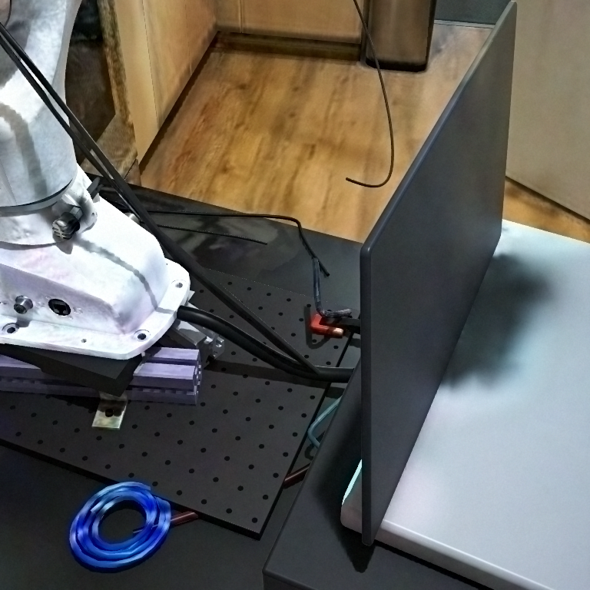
* **pixel 274,266 z distance from camera:** 95.5 centimetres
* **shallower of pixel 204,524 and pixel 309,150:** Pixel 204,524
* **camera depth of pixel 437,508:** 57.4 centimetres
* **pixel 111,251 vs pixel 465,531 nearer:** Pixel 465,531
* **camera-to-pixel 115,371 distance:** 72.2 centimetres
